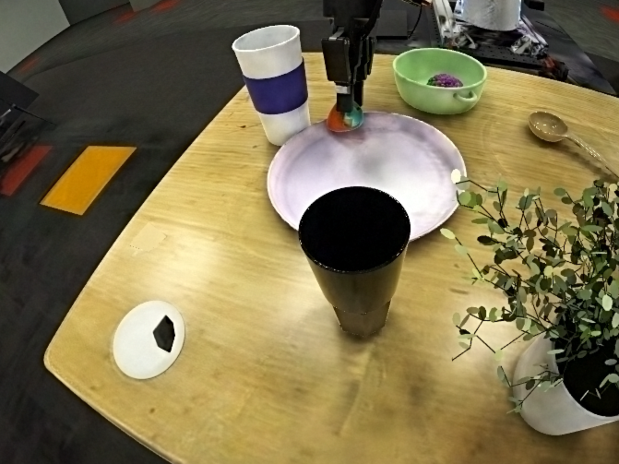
Q1. From where this photo was taken, how far away is the green plant at pixel (565, 391) (millimetres)? Number only.
A1. 168

Q2. Distance from camera to the white cup at pixel (284, 63) minus distance to the black cup at pixel (363, 247): what is it (millimetres)? Number only.
A2. 107

Q3. Need the farther of the surface at (319, 67) and the toy strawberry at pixel (345, 120) from the camera.
A3. surface at (319, 67)

